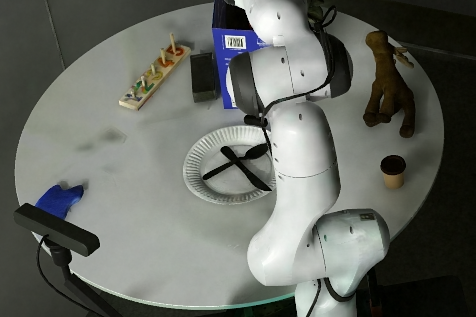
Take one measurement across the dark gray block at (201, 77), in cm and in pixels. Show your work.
Actual size ≈ 5.2 cm
Opposite edges: (191, 78), (214, 76)
Size in the image = √((214 − 191)² + (78 − 76)²) = 23 px
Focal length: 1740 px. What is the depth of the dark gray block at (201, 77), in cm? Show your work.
Depth = focal length × actual size ÷ size in the image = 1740 × 5.2 ÷ 23 = 393.4 cm
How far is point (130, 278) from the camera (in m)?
3.437
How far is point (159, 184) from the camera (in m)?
3.616
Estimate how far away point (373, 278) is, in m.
3.482
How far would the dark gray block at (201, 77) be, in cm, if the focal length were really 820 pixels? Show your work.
Depth = focal length × actual size ÷ size in the image = 820 × 5.2 ÷ 23 = 185.4 cm
